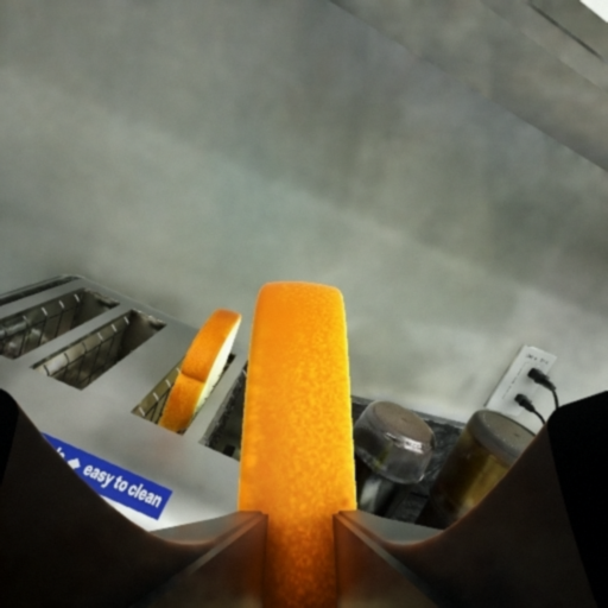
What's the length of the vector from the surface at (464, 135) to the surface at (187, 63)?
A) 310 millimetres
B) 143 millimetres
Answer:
A
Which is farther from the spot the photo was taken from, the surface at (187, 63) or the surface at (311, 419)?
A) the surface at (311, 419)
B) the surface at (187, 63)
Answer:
B
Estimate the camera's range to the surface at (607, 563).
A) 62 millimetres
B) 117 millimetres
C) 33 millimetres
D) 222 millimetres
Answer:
C
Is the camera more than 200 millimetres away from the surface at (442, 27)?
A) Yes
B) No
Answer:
A
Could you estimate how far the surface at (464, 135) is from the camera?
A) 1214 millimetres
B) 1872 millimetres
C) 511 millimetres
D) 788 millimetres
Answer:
C
